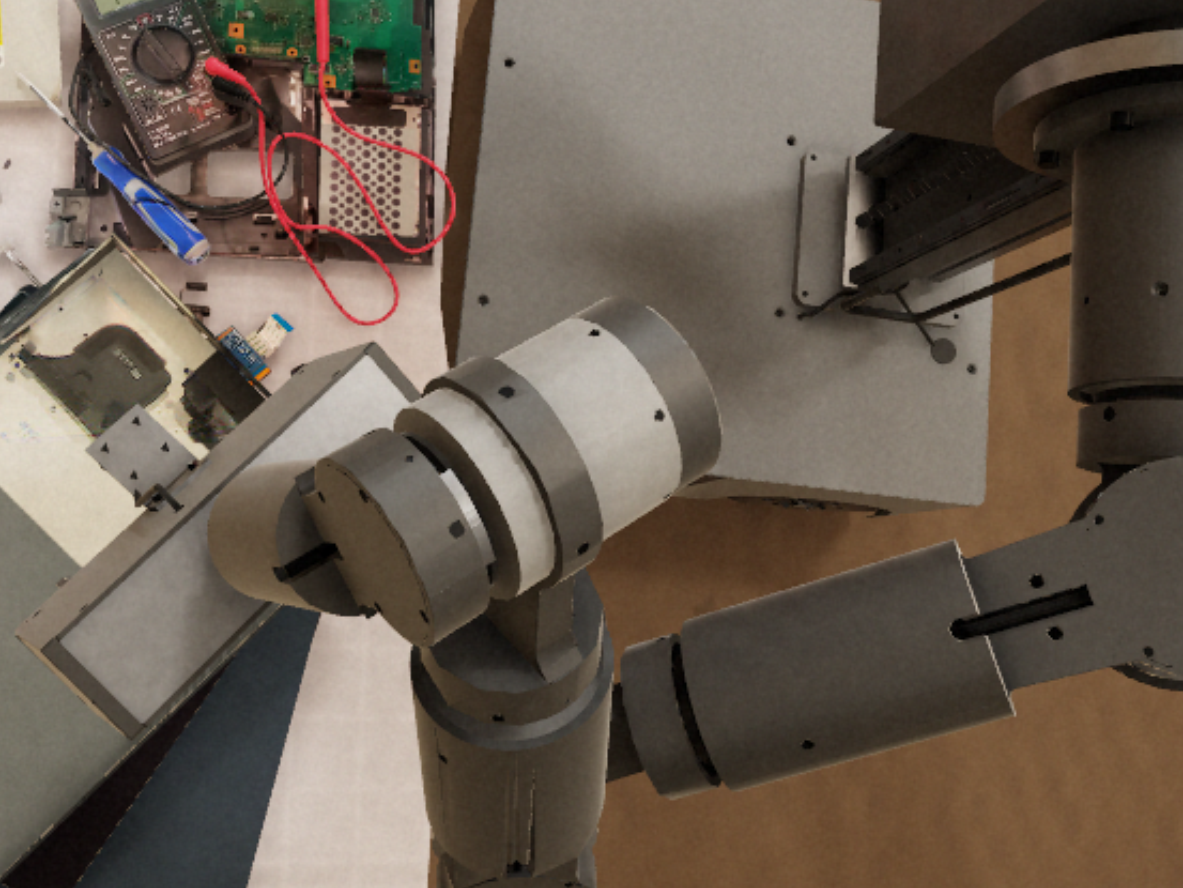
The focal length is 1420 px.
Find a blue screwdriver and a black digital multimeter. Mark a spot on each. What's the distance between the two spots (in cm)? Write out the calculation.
Blue screwdriver: at (157, 202), depth ≈ 90.8 cm
Black digital multimeter: at (176, 58), depth ≈ 91.4 cm
Difference in the image plane ≈ 9.3 cm
Depth difference = 91.4 - 90.8 = 0.6 cm
Straight-line distance = √(difference in the image plane² + depth difference²) = √(9.3² + 0.6²) = 9.3 cm
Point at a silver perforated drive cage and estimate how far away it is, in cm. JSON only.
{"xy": [381, 172], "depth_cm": 95.7}
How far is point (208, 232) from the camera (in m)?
0.931
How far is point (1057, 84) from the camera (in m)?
0.610
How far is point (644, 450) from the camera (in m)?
0.385
